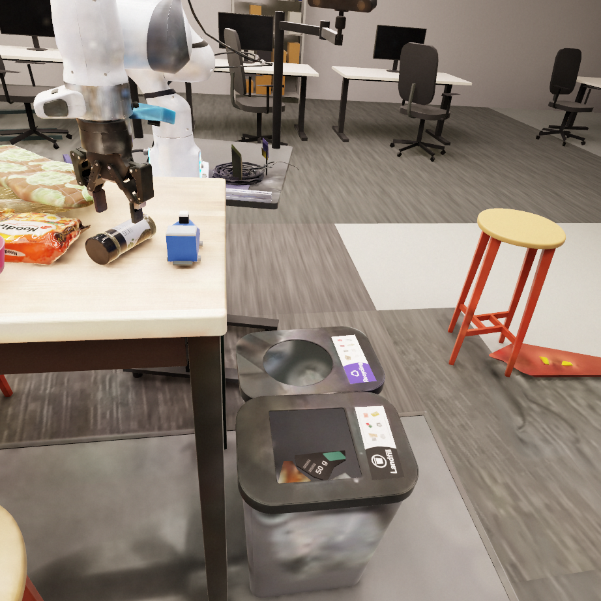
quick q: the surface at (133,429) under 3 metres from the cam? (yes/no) yes
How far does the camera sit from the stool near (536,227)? 1.82 metres
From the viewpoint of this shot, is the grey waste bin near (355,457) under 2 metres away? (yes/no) yes
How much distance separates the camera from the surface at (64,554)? 1.35 metres
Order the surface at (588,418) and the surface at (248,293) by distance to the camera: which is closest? the surface at (588,418)
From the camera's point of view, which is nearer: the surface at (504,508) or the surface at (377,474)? the surface at (377,474)
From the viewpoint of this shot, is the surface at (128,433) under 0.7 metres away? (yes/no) no
